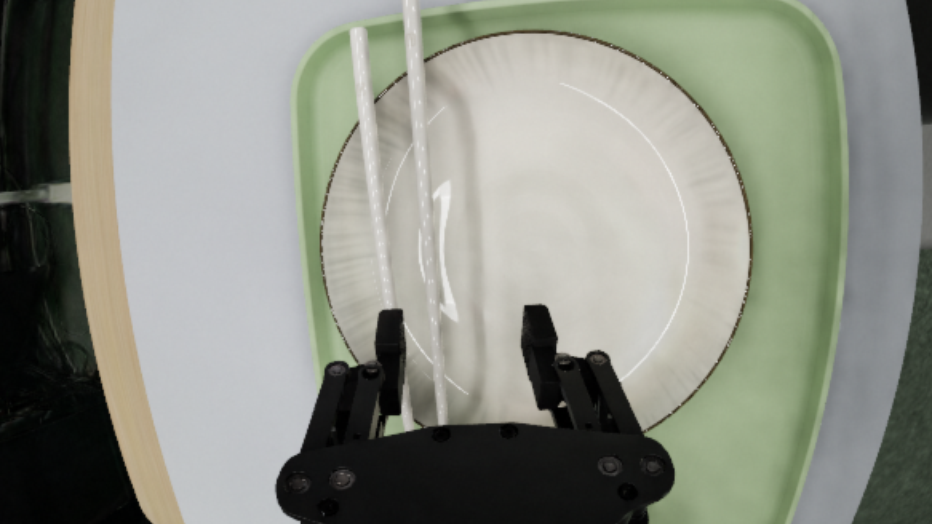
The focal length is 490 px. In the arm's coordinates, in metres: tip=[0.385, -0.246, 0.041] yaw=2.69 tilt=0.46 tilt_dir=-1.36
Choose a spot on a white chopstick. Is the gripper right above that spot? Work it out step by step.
White chopstick: at (411, 27)
Going straight down, the gripper lands at: (497, 289)
Gap right in the picture ≈ -0.024 m
Gap up in the picture ≈ 0.111 m
Picture right, in the arm's axes = (cos(yaw), sin(yaw)) = (cos(2.69), sin(2.69)) = (-0.900, 0.436)
Picture up, in the arm's axes = (-sin(yaw), cos(yaw)) = (-0.436, -0.900)
Move = gap right × picture right + gap up × picture up = -0.024 × (-0.900, 0.436) + 0.111 × (-0.436, -0.900) = (-0.027, -0.110) m
New position = tip + move = (0.385, -0.246) + (-0.027, -0.110) = (0.358, -0.356) m
Length of the move = √((-0.027)² + (-0.110)²) = 0.113 m
Lined up (within 0.02 m)? 0.113 ≥ 0.02, so no
